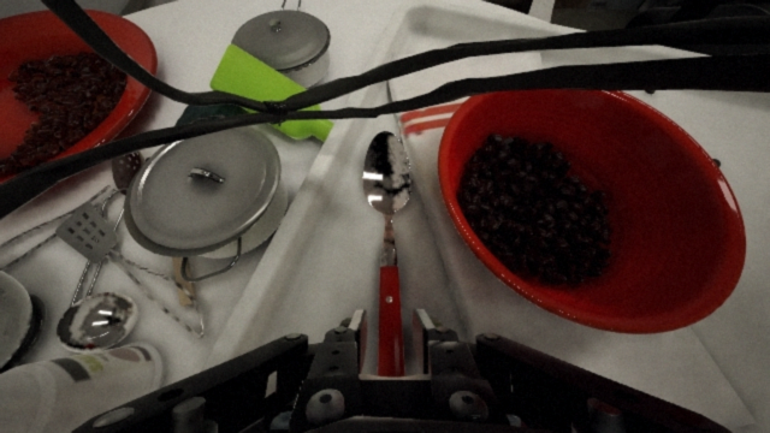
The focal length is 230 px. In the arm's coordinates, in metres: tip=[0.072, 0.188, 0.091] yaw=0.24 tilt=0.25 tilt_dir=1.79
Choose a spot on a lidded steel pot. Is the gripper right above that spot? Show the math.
Lidded steel pot: at (248, 239)
Going straight down, the gripper lands at: (388, 326)
Error right in the image ≈ -0.099 m
Error up in the image ≈ 0.055 m
Image right, in the arm's axes = (cos(yaw), sin(yaw)) = (cos(0.24), sin(0.24)) = (0.971, 0.238)
Image up, in the arm's axes = (-sin(yaw), cos(yaw)) = (-0.238, 0.971)
Move = error right * image right + error up * image up = -0.099 * (0.971, 0.238) + 0.055 * (-0.238, 0.971) = (-0.109, 0.030) m
Goal = tip + move = (0.072, 0.188) + (-0.109, 0.030) = (-0.037, 0.218) m
Distance to move = sqrt((-0.109)^2 + 0.030^2) = 0.113 m
Lined up (within 0.02 m)? 0.113 >= 0.02, so no
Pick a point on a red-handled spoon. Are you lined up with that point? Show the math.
Red-handled spoon: at (383, 165)
Going straight down, the gripper lands at: (388, 326)
Error right in the image ≈ -0.004 m
Error up in the image ≈ 0.121 m
Image right, in the arm's axes = (cos(yaw), sin(yaw)) = (cos(0.24), sin(0.24)) = (0.971, 0.238)
Image up, in the arm's axes = (-sin(yaw), cos(yaw)) = (-0.238, 0.971)
Move = error right * image right + error up * image up = -0.004 * (0.971, 0.238) + 0.121 * (-0.238, 0.971) = (-0.033, 0.117) m
Goal = tip + move = (0.072, 0.188) + (-0.033, 0.117) = (0.039, 0.305) m
Distance to move = sqrt((-0.033)^2 + 0.117^2) = 0.122 m
Lined up (within 0.02 m)? 0.122 >= 0.02, so no
